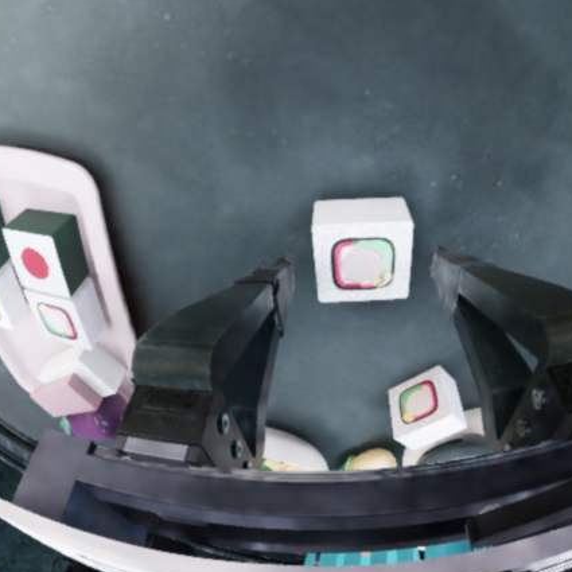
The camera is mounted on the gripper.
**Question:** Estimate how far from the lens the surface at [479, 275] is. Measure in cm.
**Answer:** The depth is 10 centimetres.

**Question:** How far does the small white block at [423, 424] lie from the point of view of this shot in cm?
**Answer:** The depth is 18 centimetres.

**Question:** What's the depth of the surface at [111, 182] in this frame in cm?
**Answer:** It's roughly 15 centimetres from the lens.

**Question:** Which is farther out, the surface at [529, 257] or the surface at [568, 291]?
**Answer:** My answer is the surface at [529, 257].

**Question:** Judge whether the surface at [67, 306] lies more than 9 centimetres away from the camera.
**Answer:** Yes.

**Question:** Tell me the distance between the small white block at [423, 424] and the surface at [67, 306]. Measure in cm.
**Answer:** 20 centimetres or so.

